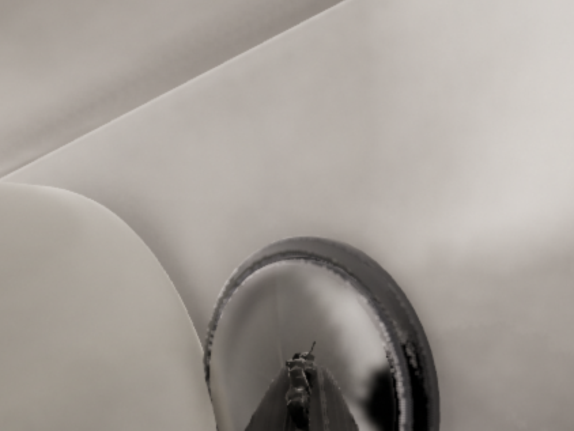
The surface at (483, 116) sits 100 mm from the camera.
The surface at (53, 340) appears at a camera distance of 113 mm.
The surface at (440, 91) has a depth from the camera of 105 mm.
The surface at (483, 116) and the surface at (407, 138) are 13 mm apart.
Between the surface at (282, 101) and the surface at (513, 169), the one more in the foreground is the surface at (513, 169).
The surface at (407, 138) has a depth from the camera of 108 mm.
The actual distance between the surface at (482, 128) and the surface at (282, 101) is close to 41 mm.
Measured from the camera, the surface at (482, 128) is 100 mm away.
